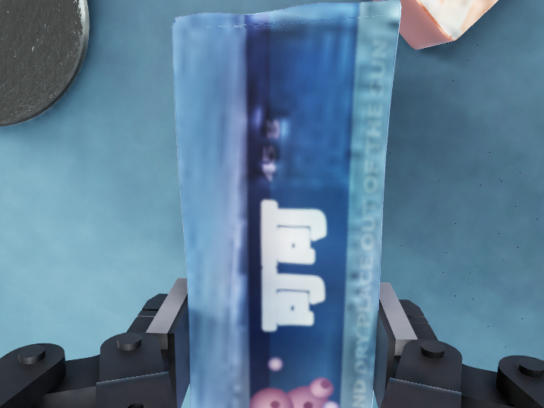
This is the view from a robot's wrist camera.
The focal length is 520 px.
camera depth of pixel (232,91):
11.9 cm
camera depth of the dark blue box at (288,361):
13.4 cm
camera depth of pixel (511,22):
19.3 cm
